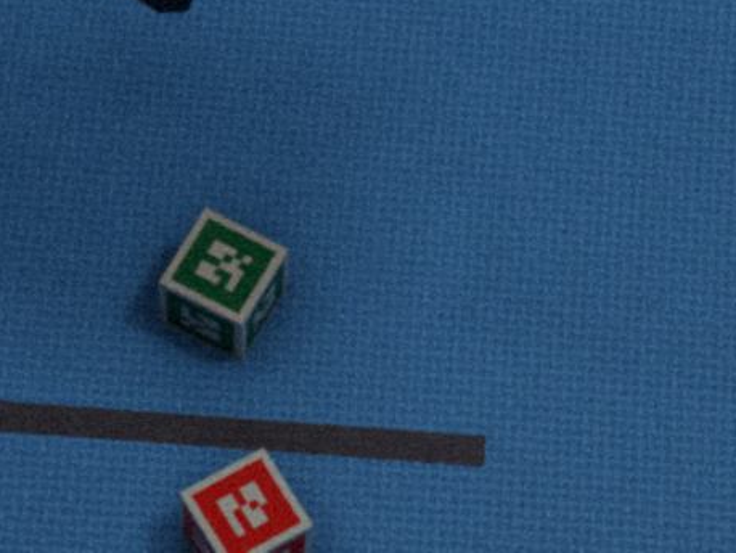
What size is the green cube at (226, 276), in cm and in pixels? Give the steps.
Actual size ≈ 4.4 cm
Endpoints: (194, 339), (250, 231)
Apparent size = sqrt((250 - 194)^2 + (339 - 231)^2) = 122 px
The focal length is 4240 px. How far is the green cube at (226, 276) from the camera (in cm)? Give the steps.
Distance = focal length * actual size / apparent size = 4240 * 4.4 / 122 = 152.9 cm
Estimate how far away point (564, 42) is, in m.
1.53
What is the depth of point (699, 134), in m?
1.52
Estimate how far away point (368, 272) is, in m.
1.49
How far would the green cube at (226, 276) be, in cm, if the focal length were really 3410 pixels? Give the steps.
Distance = focal length * actual size / apparent size = 3410 * 4.4 / 122 = 123.0 cm
